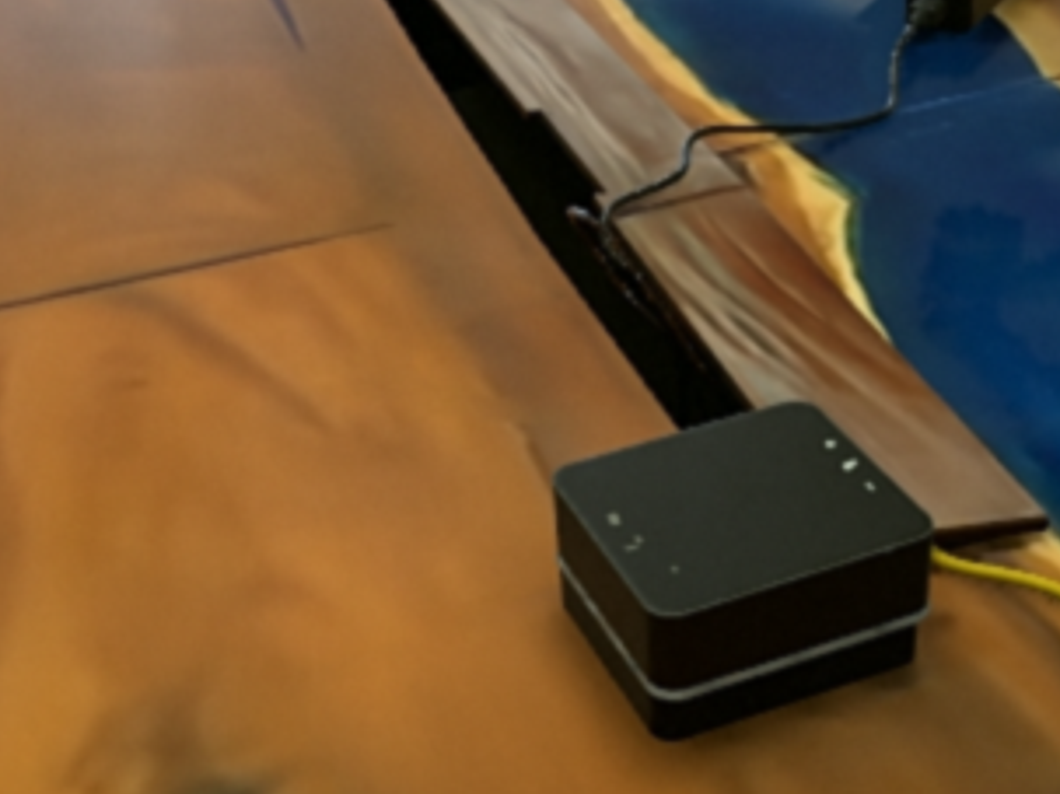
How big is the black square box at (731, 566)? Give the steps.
Physical size ≈ 15.6 cm
Opposite edges: (573, 619), (919, 504)
Apparent size = sqrt((919 - 573)^2 + (619 - 504)^2) = 365 px
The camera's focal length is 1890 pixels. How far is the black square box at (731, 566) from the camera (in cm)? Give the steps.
Depth = focal length * physical size / apparent size = 1890 * 15.6 / 365 = 80.8 cm
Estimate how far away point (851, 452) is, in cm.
81.6
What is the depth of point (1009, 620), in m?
0.83
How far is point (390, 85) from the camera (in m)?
1.38
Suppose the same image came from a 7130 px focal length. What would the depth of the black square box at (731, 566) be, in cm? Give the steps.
Depth = focal length * physical size / apparent size = 7130 * 15.6 / 365 = 304.7 cm
